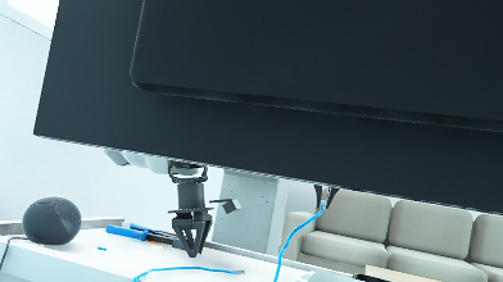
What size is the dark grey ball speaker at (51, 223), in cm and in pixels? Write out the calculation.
Actual span ≈ 8.8 cm
Opposite edges: (51, 196), (51, 244)
Apparent span = 244 − 196 = 48 px
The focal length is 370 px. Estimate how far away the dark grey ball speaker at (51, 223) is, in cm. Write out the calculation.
Distance from the camera = focal length × actual span / apparent span = 370 × 8.8 / 48 = 67.8 cm
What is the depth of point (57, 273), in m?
0.559
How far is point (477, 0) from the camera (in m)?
0.309
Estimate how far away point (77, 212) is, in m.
0.709
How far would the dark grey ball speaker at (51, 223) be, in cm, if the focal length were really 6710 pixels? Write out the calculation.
Distance from the camera = focal length × actual span / apparent span = 6710 × 8.8 / 48 = 1230.2 cm
